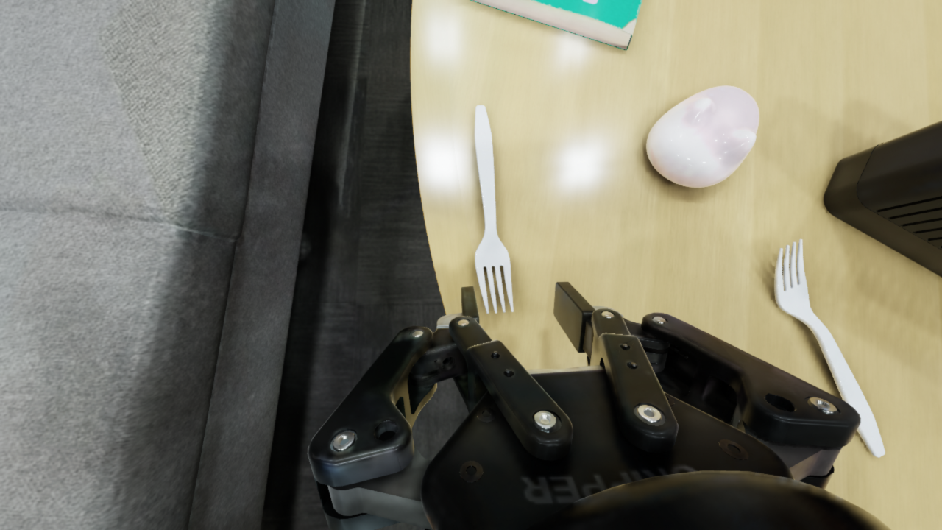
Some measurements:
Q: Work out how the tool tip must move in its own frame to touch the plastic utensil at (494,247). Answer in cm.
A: left by 0.4 centimeters, up by 1.4 centimeters and forward by 5.5 centimeters
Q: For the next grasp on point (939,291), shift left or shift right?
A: right
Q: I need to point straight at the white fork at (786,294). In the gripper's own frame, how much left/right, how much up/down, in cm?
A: right by 21.1 centimeters and down by 2.0 centimeters
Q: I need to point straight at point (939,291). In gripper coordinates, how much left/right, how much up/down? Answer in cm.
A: right by 34.2 centimeters and down by 2.2 centimeters
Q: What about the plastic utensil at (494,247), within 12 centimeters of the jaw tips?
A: yes
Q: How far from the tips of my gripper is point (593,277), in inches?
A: approximately 3.3 inches
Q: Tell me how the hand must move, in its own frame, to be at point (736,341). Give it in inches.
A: right by 6.8 inches, down by 2.0 inches and forward by 0.9 inches
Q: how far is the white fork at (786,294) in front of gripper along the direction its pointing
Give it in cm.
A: approximately 3.1 centimeters
